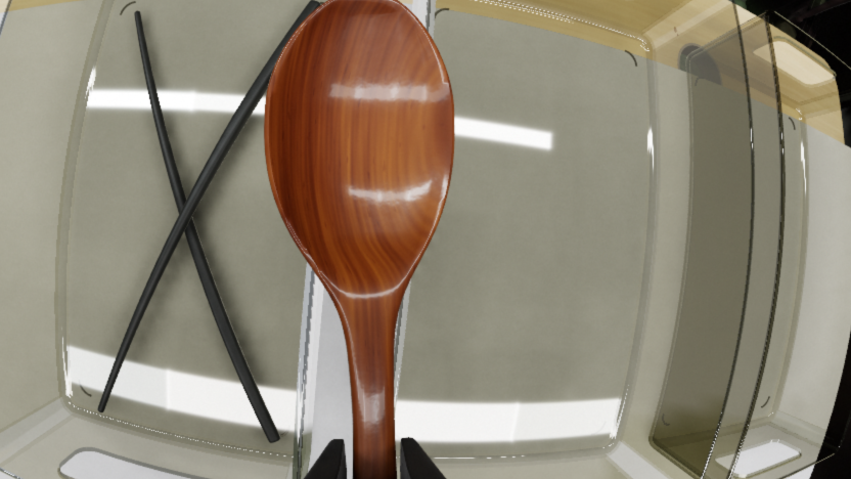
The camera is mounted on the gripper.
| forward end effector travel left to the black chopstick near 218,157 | 0.112 m. |
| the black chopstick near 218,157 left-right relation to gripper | Left. |
